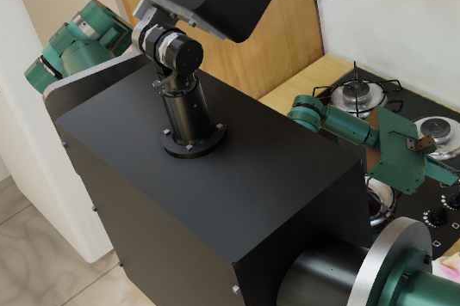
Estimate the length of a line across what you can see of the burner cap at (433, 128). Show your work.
Actual span ~ 6.4 cm
Edge pixels: (420, 128), (450, 128)
Span in pixels = 450 - 420 = 30 px
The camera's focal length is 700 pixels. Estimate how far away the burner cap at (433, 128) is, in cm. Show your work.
Depth = focal length * actual span / span in pixels = 700 * 6.4 / 30 = 149.3 cm
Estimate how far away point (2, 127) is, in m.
2.391
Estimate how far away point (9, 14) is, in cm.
196.7
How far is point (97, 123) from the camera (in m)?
0.767
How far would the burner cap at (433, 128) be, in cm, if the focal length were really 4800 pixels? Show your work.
Depth = focal length * actual span / span in pixels = 4800 * 6.4 / 30 = 1024.0 cm
